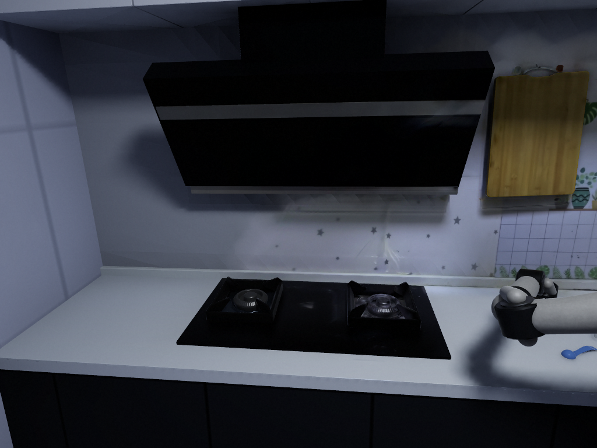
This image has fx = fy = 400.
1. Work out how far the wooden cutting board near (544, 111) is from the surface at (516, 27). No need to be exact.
0.3 metres.
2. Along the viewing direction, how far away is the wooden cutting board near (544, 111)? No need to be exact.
1.2 metres.
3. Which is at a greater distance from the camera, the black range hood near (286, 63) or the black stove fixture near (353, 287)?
The black stove fixture.
